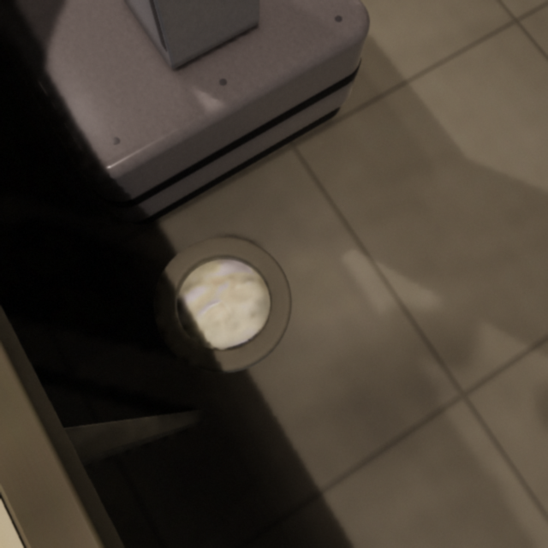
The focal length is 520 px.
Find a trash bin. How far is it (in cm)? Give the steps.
Position in the image: (219, 294)
Edge pixels: (161, 273), (283, 334)
Apparent size = sqrt((283 - 161)**2 + (334 - 273)**2) = 136 px
True size ~ 18.7 cm
Depth = focal length * true size / apparent size = 520 * 18.7 / 136 = 71.5 cm
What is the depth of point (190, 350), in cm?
69.4
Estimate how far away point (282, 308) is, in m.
0.71
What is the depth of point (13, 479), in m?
0.18
